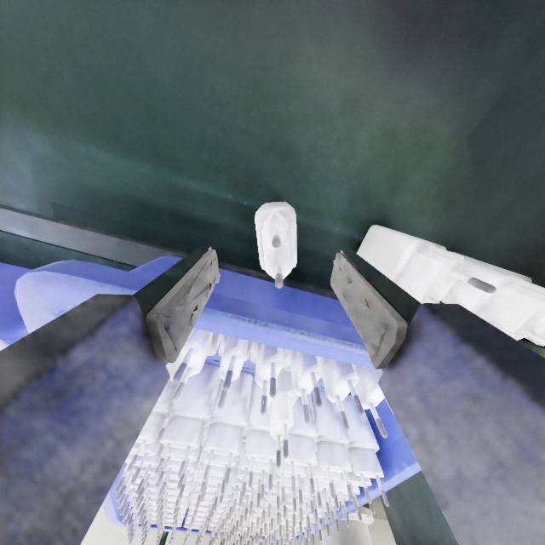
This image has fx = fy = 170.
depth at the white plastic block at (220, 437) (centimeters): 16.7
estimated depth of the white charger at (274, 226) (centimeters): 8.2
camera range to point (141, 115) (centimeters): 12.3
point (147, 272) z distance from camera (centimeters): 12.8
